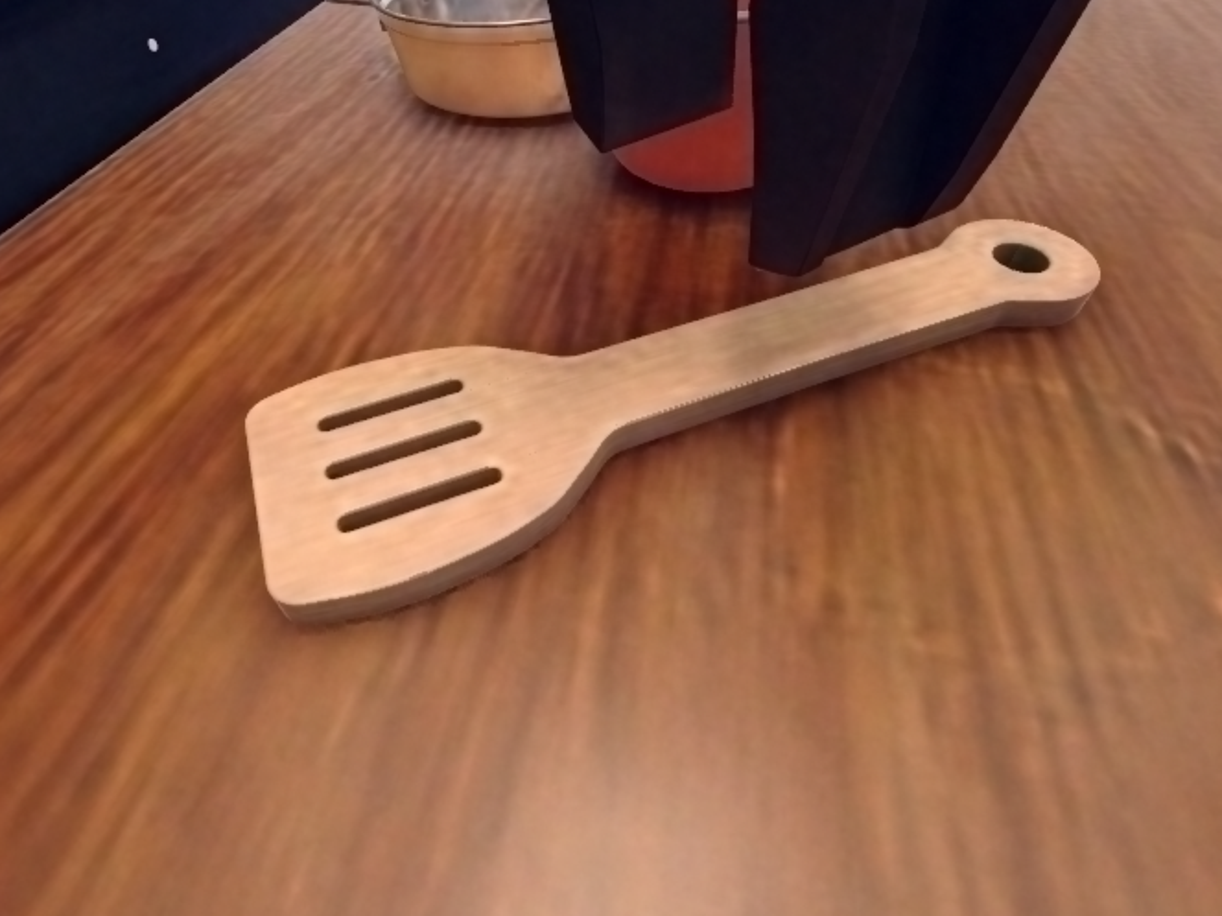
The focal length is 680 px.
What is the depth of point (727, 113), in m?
0.146
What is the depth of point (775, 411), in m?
0.116
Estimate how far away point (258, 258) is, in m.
0.165
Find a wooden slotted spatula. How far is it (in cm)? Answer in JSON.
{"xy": [502, 430], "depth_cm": 10.6}
